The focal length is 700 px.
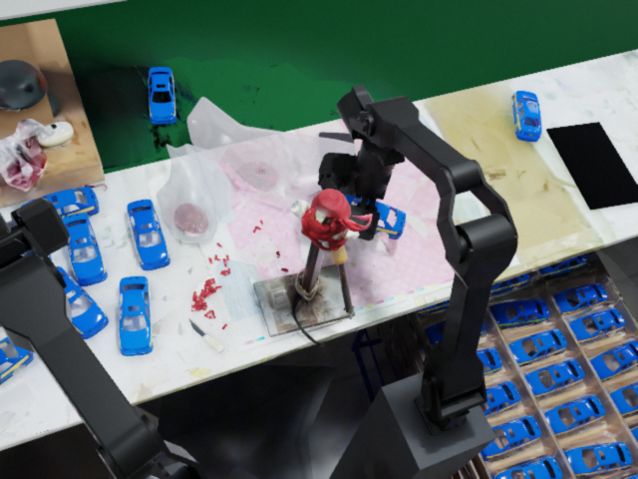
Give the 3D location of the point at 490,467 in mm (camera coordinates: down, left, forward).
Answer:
(423, -320, 1295)

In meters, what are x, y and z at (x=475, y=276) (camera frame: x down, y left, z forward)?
(0.046, -0.192, 0.856)

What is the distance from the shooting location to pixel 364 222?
3.584 feet

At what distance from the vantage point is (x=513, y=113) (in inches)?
58.64

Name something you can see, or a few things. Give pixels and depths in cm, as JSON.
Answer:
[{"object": "tool stand", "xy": [316, 292], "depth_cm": 118.9}]

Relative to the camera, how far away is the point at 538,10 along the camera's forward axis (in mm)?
1704

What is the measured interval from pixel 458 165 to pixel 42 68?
2.854ft

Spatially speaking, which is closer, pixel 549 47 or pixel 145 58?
pixel 145 58

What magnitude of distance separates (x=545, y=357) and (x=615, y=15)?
89.4 centimetres

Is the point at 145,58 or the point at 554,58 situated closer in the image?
the point at 145,58

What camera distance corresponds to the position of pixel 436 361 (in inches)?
39.32

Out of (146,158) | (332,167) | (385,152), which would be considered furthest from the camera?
(146,158)

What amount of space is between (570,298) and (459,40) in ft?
2.093

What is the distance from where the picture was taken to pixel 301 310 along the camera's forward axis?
1.167 m

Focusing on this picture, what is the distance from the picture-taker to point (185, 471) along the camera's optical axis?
0.650 meters

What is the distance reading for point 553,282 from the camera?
1.526 meters

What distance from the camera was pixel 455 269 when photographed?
865 mm

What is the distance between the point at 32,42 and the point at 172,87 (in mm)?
280
